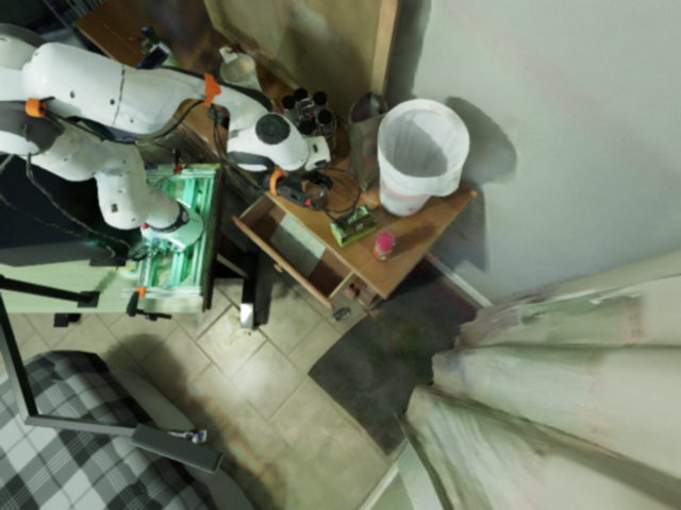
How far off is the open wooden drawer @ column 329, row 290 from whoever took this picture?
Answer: 128.4 cm
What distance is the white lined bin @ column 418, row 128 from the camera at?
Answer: 92.2 cm
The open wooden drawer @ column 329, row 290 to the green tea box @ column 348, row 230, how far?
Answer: 40.3 cm
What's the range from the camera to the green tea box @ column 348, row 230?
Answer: 95.3 cm
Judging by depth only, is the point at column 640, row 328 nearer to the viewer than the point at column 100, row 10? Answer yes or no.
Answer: yes
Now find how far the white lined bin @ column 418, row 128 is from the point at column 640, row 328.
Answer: 69.6 cm
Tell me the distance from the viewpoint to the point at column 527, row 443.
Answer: 63.6 cm
